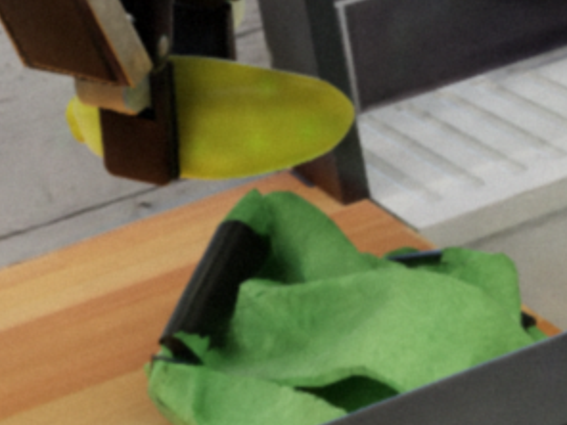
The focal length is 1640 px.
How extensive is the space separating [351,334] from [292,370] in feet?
0.07

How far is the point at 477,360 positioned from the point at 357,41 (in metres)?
0.28

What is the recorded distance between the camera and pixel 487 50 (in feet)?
2.34

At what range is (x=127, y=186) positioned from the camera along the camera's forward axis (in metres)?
0.63

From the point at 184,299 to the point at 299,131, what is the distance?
0.216 feet

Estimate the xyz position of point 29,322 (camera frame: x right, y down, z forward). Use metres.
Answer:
(-0.089, 0.039, 0.573)

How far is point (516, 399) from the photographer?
22.0cm

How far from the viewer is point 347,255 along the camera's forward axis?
0.48 m

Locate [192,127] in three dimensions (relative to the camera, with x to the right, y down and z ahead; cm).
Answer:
(-2.5, -2.3, 44.6)

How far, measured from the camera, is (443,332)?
0.43 metres

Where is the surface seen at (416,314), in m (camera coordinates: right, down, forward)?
(0.035, 0.027, 0.432)

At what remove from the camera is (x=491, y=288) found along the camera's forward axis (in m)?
0.49

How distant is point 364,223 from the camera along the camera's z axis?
601 mm

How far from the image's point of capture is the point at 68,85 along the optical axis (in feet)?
2.00

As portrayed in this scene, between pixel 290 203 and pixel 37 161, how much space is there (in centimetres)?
14.5

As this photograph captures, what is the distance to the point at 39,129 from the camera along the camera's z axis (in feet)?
2.00

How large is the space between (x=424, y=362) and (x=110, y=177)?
0.24 metres

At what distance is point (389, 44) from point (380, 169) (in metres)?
0.07
